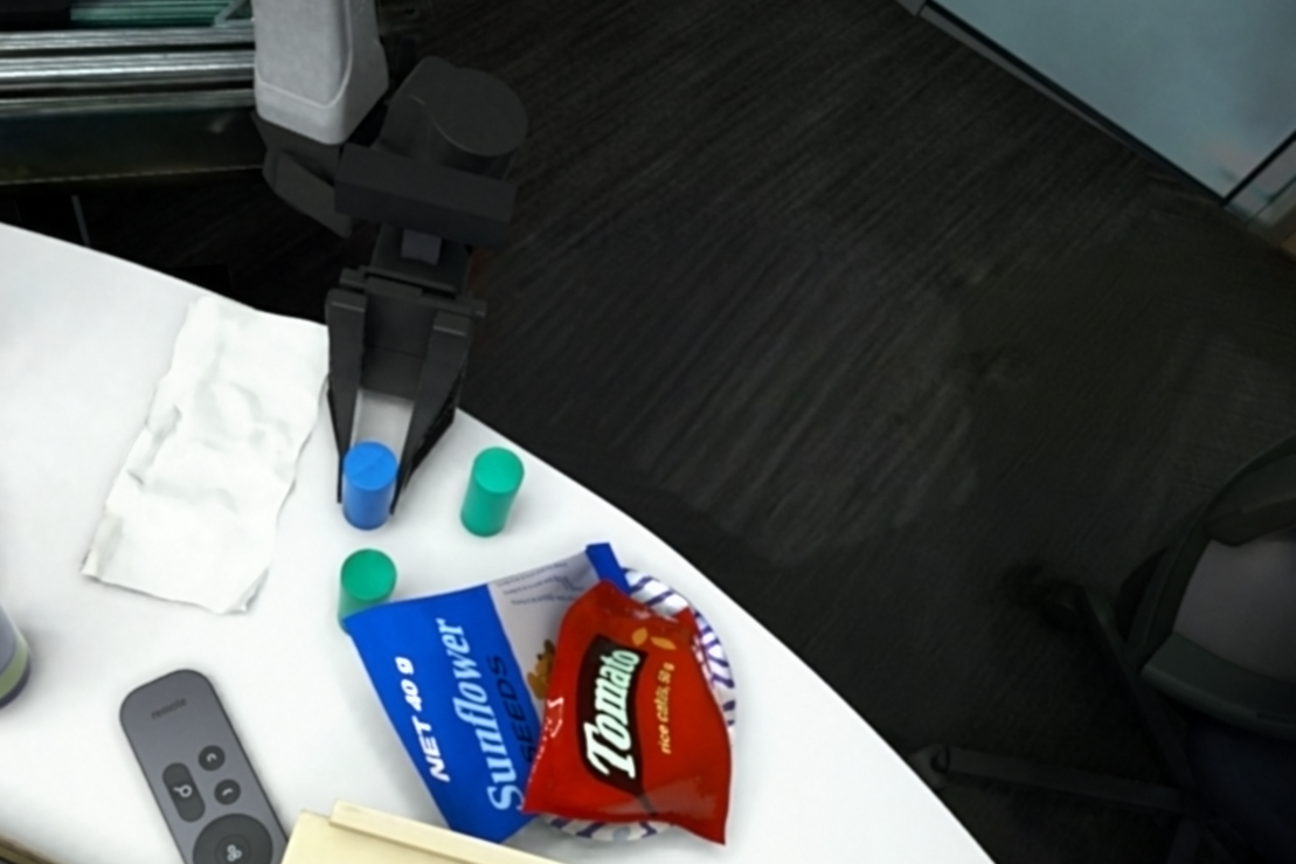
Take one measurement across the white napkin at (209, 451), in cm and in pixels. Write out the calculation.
Physical size ≈ 9.2 cm
Endpoints: (141, 429), (293, 479)
Size in the image = √((293 - 141)² + (479 - 429)²) = 160 px
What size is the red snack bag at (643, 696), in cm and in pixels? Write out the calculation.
Physical size ≈ 11.5 cm
Endpoints: (624, 822), (657, 612)
Size in the image = √((657 - 624)² + (822 - 612)²) = 213 px
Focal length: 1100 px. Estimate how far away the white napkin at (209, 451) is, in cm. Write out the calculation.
Distance = focal length · physical size / size in the image = 1100 · 9.2 / 160 = 63.2 cm
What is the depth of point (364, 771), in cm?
59.1
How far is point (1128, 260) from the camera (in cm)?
205.0
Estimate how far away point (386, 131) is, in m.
0.609
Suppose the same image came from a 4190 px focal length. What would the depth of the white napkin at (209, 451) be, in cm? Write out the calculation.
Distance = focal length · physical size / size in the image = 4190 · 9.2 / 160 = 240.9 cm
